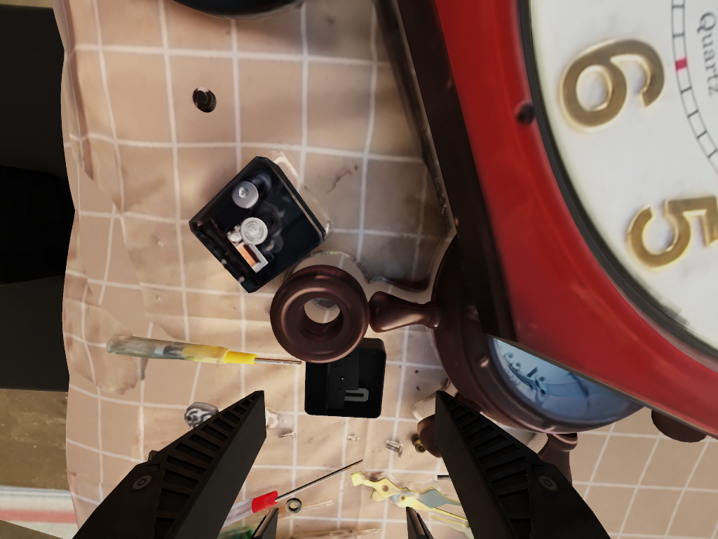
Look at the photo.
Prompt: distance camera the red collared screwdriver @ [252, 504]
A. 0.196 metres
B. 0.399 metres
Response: A. 0.196 metres

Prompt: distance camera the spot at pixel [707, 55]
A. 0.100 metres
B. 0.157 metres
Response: A. 0.100 metres

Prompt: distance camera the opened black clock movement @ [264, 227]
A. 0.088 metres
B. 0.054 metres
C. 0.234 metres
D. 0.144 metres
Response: D. 0.144 metres

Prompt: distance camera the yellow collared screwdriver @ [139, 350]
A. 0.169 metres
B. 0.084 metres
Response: A. 0.169 metres

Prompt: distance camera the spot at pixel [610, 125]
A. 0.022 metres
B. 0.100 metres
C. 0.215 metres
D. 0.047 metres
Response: B. 0.100 metres

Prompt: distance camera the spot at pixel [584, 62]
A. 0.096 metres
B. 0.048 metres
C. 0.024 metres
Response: A. 0.096 metres

